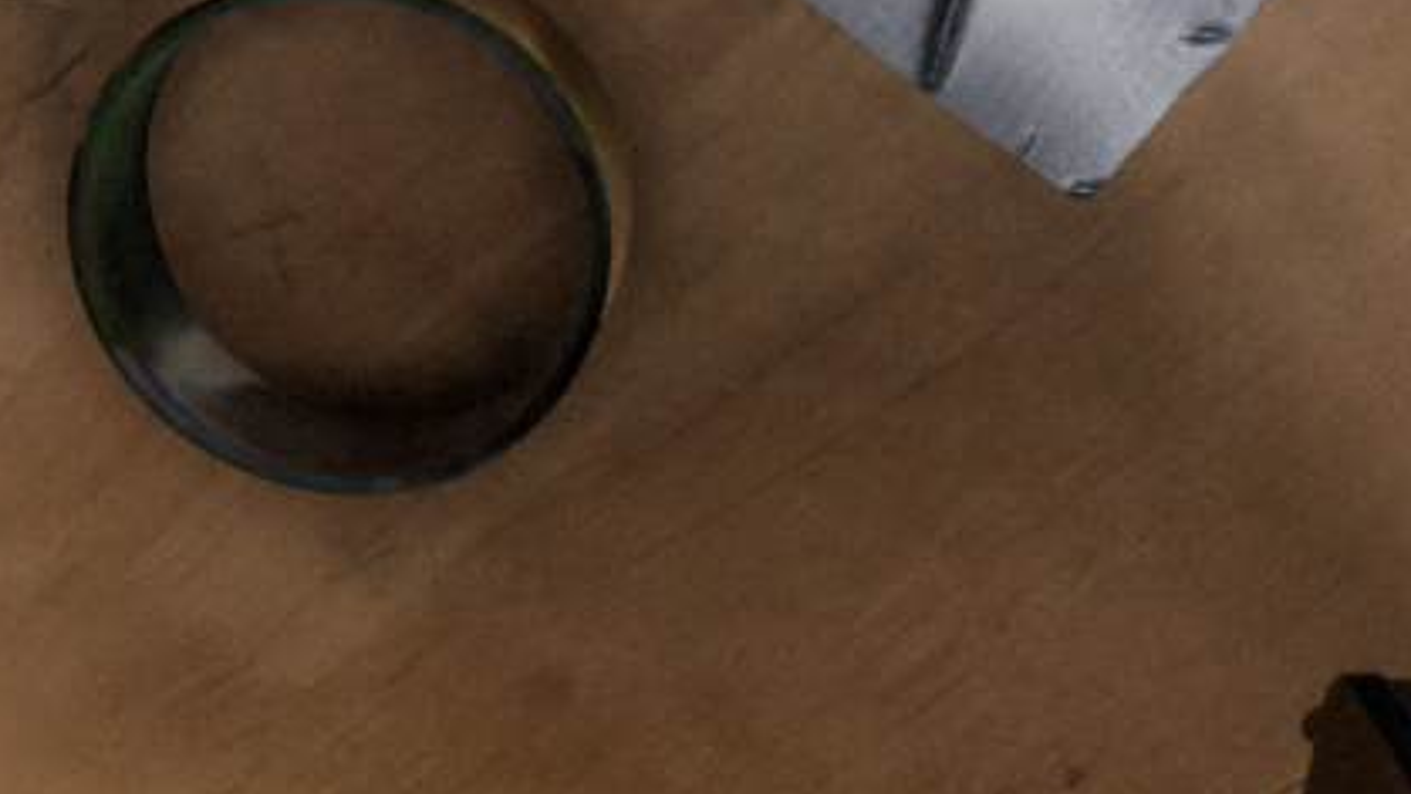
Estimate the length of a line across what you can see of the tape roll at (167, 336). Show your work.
Real span ~ 7.9 cm
Opposite edges: (101, 88), (593, 335)
Span in the image = sqrt((593 - 101)**2 + (335 - 88)**2) = 551 px
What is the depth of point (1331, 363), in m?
0.296
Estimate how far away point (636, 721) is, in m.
0.326
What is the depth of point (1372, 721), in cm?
9.2
